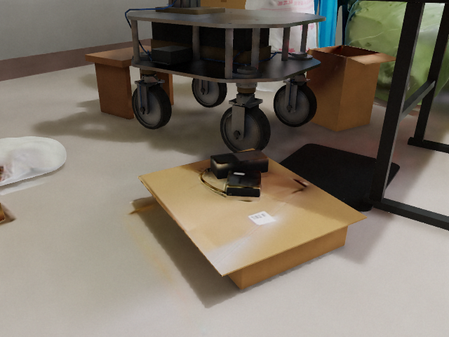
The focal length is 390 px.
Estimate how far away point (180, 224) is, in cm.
76.0
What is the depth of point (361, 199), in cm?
100.8
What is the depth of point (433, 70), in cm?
124.4
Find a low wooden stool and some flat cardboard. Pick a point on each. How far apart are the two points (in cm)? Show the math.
Low wooden stool: at (116, 61), depth ≈ 146.3 cm
Flat cardboard: at (237, 232), depth ≈ 73.9 cm
Gap in the image plane ≈ 67.5 cm
Depth gap = 146.3 - 73.9 = 72.4 cm
Distance = √(gap in the image plane² + depth gap²) = √(67.5² + 72.4²) = 99.0 cm
